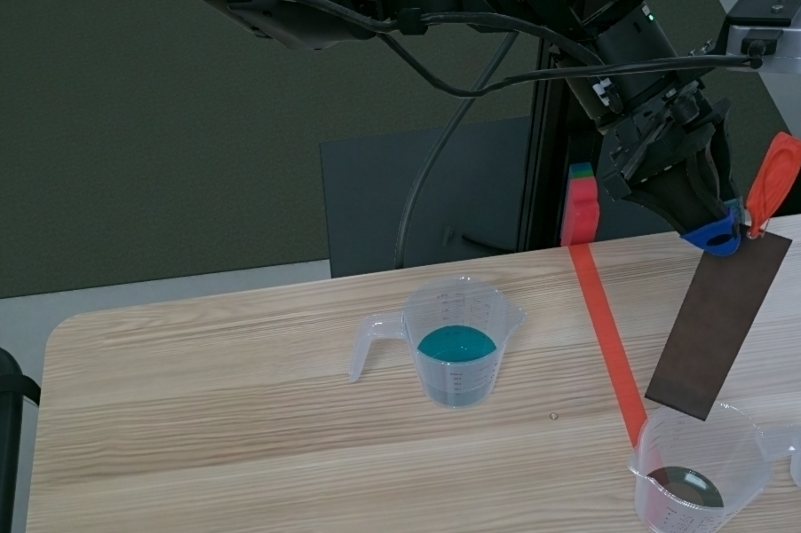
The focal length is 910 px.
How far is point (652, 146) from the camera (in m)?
0.51
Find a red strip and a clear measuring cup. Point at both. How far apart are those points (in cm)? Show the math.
Red strip: at (722, 333), depth ≈ 59.1 cm
Clear measuring cup: at (669, 454), depth ≈ 73.9 cm
Gap across the image ≈ 9.2 cm
Depth gap = 73.9 - 59.1 = 14.8 cm
Total distance = sqrt(gap across the image^2 + depth gap^2) = sqrt(9.2^2 + 14.8^2) = 17.4 cm
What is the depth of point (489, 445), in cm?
78.7
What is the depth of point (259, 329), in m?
0.89
